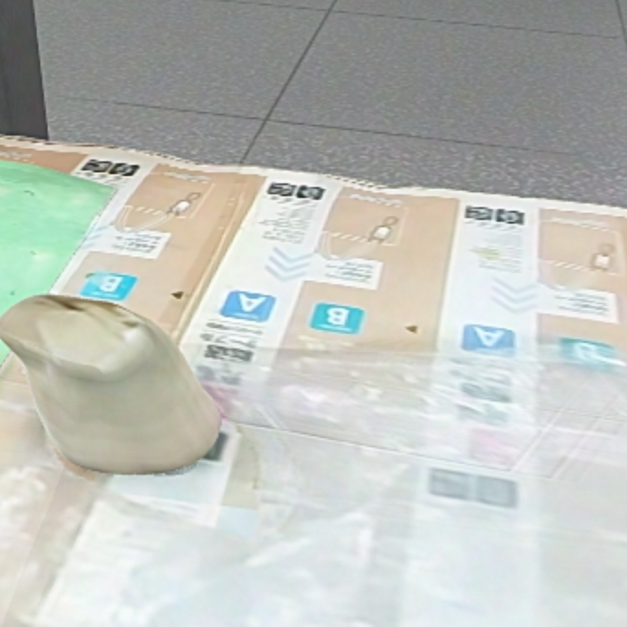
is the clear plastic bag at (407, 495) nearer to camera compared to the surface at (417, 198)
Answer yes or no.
Yes.
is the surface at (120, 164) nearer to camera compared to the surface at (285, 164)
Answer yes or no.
Yes.
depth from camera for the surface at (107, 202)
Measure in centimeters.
Maybe 46.4cm.
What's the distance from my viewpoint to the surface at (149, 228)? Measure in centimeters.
Around 44.6cm.
